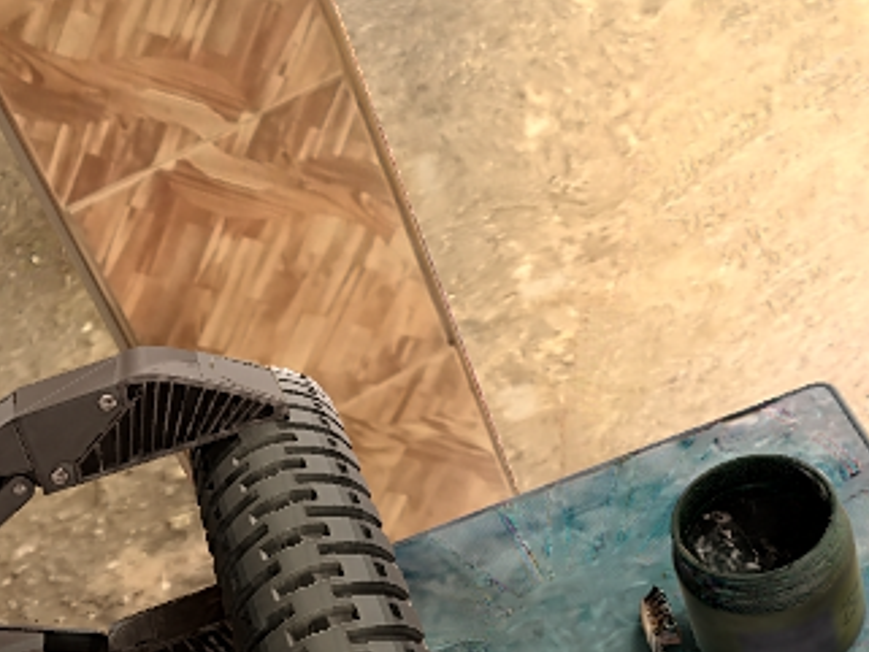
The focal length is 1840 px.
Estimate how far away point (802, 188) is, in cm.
239.5
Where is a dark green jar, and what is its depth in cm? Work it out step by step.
Pixel: (797, 553)
Opposite edges: (682, 593), (854, 543)
Size in pixels = sqrt((854 - 682)**2 + (593 - 543)**2) = 179 px
Physical size ~ 8.6 cm
Distance from the camera = focal length * physical size / size in pixels = 1840 * 8.6 / 179 = 88.4 cm
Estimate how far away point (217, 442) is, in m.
0.51
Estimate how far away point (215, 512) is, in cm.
48.9
